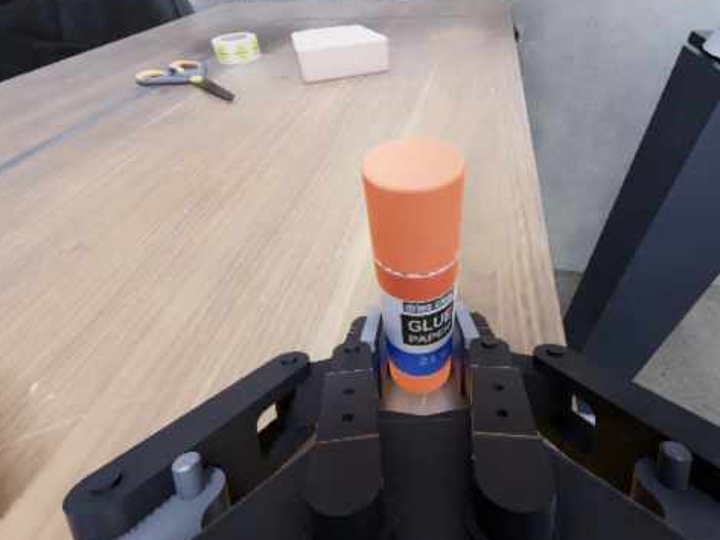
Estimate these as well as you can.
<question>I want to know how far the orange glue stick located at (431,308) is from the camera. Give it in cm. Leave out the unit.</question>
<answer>11.1</answer>
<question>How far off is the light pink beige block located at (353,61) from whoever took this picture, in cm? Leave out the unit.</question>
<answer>44.2</answer>
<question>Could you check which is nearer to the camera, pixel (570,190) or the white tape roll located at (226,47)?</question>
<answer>white tape roll located at (226,47)</answer>
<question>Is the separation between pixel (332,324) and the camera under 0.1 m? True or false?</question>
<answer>false</answer>
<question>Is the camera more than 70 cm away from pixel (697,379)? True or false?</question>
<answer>true</answer>
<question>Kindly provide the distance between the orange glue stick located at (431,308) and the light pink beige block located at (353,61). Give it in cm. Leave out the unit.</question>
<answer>43.0</answer>
